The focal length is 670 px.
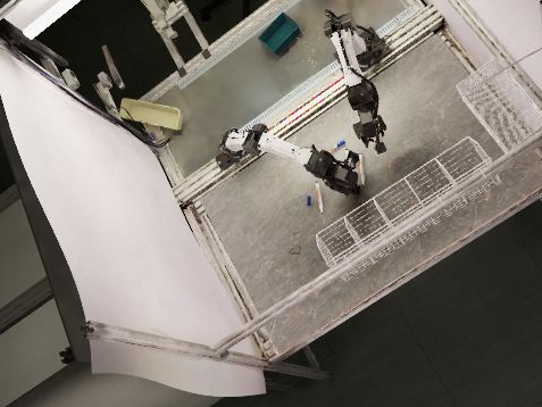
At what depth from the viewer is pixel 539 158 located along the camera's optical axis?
2.20m

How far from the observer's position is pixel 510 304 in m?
2.83

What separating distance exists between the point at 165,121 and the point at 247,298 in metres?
0.87

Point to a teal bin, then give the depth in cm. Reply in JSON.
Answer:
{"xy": [278, 32], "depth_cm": 276.3}

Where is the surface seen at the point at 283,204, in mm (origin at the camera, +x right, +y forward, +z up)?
(47, 2530, -2)

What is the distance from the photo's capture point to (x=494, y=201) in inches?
87.40

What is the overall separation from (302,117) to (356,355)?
3.703 feet

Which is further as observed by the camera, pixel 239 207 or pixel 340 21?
pixel 239 207

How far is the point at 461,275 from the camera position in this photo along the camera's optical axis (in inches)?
115.78

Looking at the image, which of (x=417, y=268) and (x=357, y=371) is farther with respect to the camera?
(x=357, y=371)

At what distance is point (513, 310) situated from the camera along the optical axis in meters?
2.81

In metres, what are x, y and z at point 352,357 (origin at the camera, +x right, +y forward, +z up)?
(0.369, 3.026, -0.695)

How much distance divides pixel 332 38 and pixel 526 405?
1.67m

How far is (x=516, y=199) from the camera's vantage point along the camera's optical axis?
2194 millimetres

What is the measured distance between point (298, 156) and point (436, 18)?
81.2 centimetres

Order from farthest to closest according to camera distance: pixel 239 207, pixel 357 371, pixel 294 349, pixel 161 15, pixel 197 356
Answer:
pixel 357 371, pixel 161 15, pixel 239 207, pixel 294 349, pixel 197 356

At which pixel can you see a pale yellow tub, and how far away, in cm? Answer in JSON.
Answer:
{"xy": [171, 114], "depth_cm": 286.2}

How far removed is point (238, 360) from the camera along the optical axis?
220.6cm

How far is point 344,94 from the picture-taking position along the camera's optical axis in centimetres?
258.5

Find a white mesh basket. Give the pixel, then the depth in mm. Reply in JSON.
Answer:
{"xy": [518, 86], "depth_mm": 1917}
